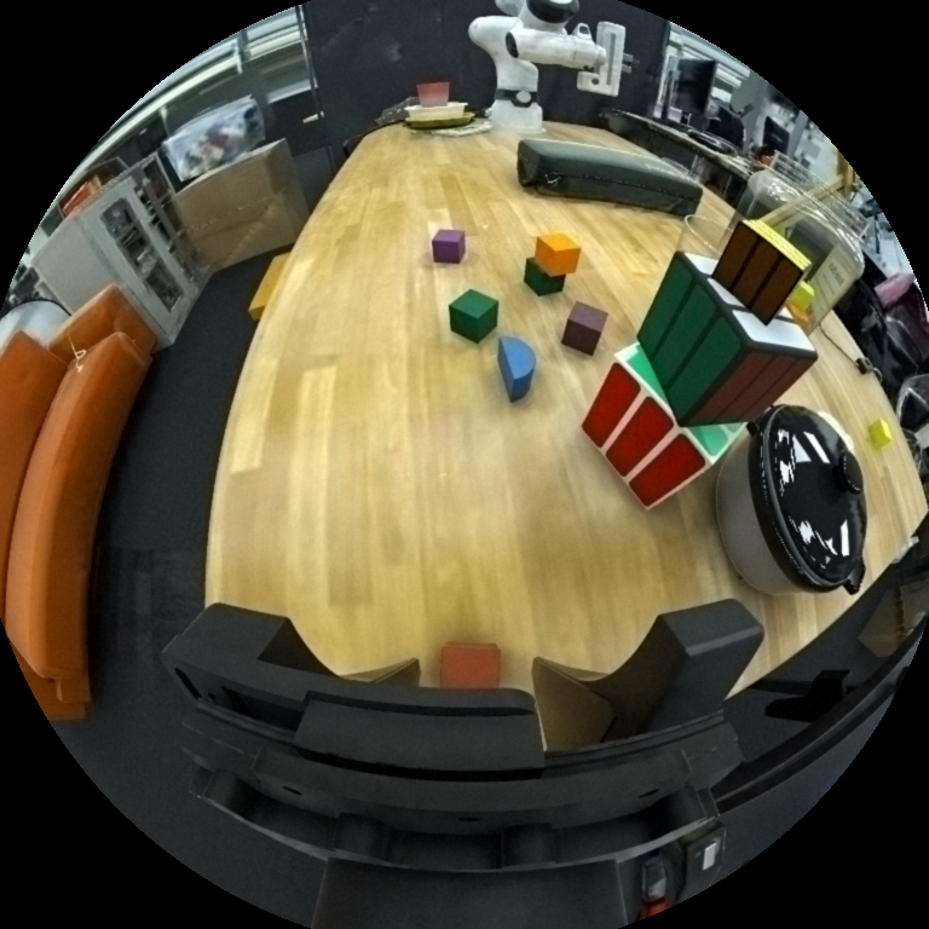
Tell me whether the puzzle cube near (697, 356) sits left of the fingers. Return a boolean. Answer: False
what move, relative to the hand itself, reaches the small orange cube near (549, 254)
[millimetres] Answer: About 55 mm right, 220 mm up and 150 mm forward.
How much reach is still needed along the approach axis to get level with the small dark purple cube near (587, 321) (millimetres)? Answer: Roughly 127 mm.
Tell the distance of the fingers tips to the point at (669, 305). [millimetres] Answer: 183 mm away.
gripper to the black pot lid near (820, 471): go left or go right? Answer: Easy: right.
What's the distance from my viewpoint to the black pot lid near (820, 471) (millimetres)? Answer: Maybe 112 mm.
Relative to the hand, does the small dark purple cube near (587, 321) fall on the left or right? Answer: From what I can see, right.
